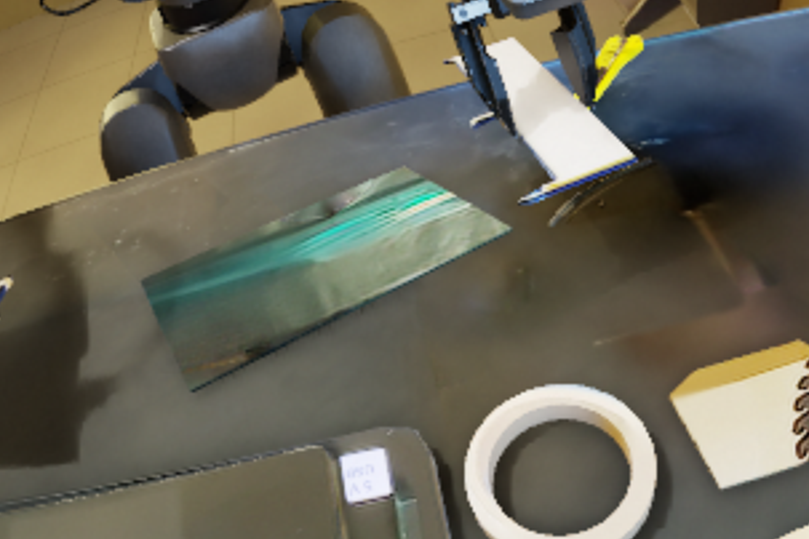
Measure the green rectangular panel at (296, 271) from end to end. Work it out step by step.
True size ≈ 21.7 cm
Edges: (165, 337), (451, 194)
Size in the image = √((451 - 165)² + (337 - 194)²) = 320 px
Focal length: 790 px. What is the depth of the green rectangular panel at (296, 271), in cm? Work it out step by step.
Distance = focal length · true size / size in the image = 790 · 21.7 / 320 = 53.6 cm
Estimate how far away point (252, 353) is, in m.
0.47
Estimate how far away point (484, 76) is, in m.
0.45
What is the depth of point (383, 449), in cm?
40.3
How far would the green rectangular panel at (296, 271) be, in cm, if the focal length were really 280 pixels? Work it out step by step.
Distance = focal length · true size / size in the image = 280 · 21.7 / 320 = 19.0 cm
